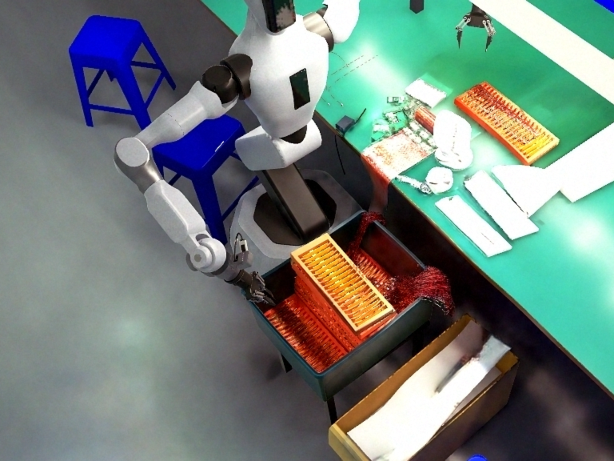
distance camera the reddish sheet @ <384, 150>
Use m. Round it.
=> 2.7
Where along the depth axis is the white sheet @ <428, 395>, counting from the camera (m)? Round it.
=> 2.7
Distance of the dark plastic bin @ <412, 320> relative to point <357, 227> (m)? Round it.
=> 0.4
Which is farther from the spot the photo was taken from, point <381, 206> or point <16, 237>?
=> point <16, 237>
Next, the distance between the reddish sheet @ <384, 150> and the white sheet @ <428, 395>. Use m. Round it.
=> 0.9
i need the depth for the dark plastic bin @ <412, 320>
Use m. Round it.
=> 2.6
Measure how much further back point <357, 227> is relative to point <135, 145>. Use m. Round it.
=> 0.6
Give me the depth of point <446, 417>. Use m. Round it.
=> 2.6
